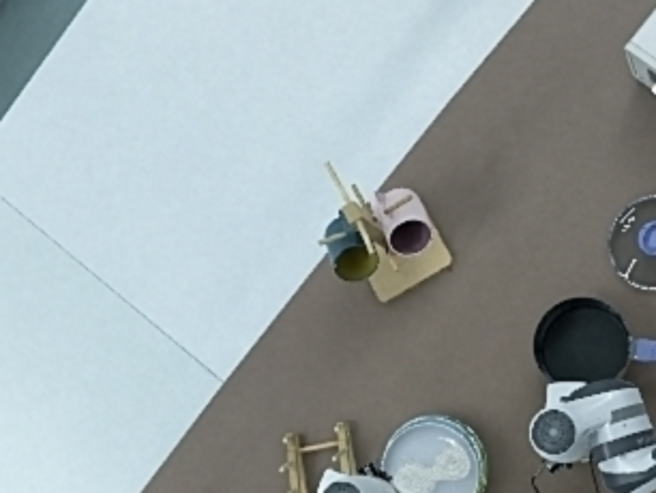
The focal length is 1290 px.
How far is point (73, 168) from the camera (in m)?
2.645
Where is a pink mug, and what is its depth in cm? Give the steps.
Position in the image: (410, 230)
Opposite edges: (388, 191), (419, 252)
Apparent size = sqrt((419 - 388)^2 + (252 - 191)^2) = 68 px
Real size: about 12.1 cm
Distance = focal length * real size / apparent size = 1290 * 12.1 / 68 = 229.5 cm
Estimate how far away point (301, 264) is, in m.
2.493
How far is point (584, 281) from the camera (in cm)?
234.4
